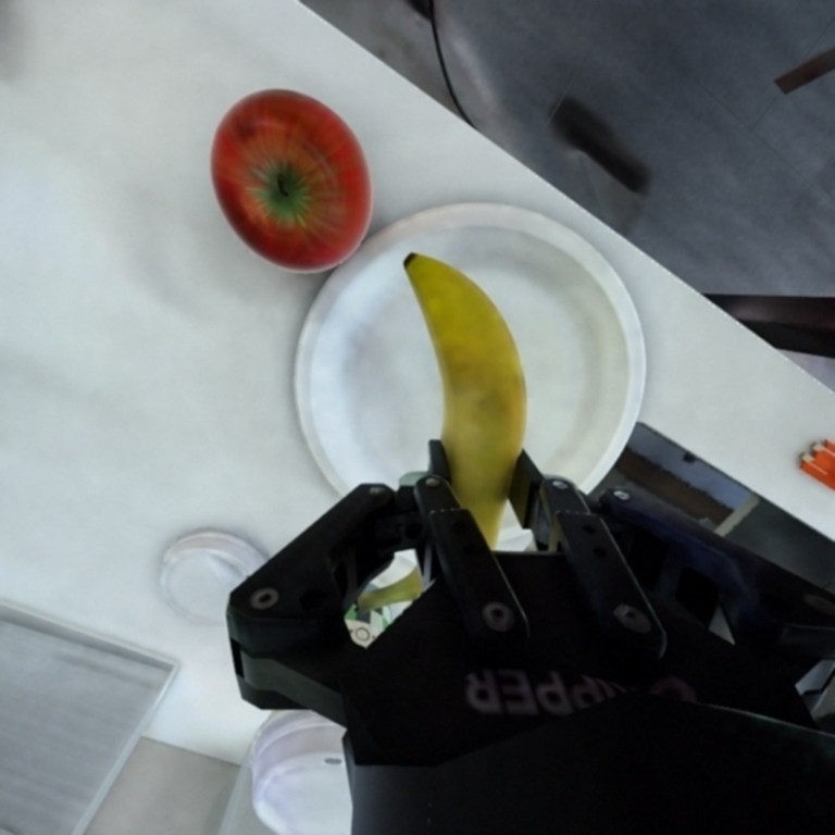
the red apple axial distance ahead of gripper ... 22 mm
wrist-cam fingertip alignment to the red apple ... 73 mm left, 119 mm up
